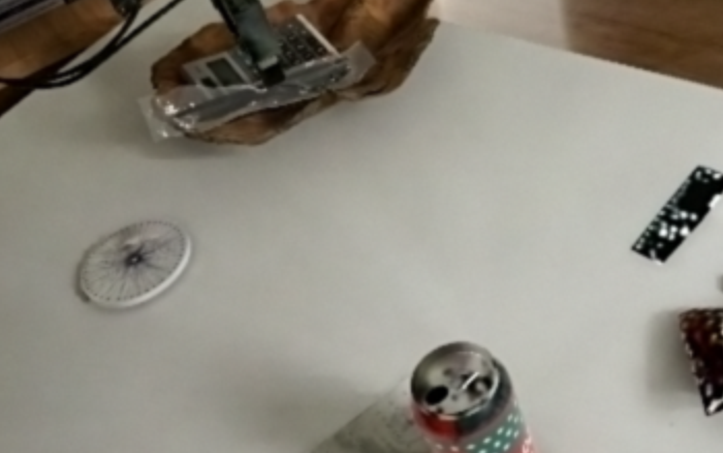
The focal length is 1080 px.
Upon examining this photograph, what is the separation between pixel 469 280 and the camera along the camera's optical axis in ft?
2.881

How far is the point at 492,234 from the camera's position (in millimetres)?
906

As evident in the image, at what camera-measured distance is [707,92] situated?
37.29 inches

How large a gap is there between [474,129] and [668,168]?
0.649 feet

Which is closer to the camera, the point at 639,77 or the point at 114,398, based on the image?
the point at 114,398

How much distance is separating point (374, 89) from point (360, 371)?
28.8 centimetres

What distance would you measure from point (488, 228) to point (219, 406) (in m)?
0.262

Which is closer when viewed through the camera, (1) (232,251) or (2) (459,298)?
(2) (459,298)

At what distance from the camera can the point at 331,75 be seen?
3.549 feet

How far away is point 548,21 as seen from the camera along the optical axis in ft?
7.735

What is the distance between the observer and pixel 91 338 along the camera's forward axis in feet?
3.184

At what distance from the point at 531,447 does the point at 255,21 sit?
451 millimetres

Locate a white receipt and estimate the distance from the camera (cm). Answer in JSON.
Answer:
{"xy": [360, 449], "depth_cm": 79.3}

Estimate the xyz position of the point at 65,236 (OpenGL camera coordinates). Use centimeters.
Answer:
(-28.3, -0.9, -108.4)

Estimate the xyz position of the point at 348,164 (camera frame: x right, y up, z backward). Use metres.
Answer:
(-0.012, 0.059, -1.031)

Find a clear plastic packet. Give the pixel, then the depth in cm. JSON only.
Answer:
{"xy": [180, 108], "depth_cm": 104.9}

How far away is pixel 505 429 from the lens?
656mm

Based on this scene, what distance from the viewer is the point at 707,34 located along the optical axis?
2.161 metres
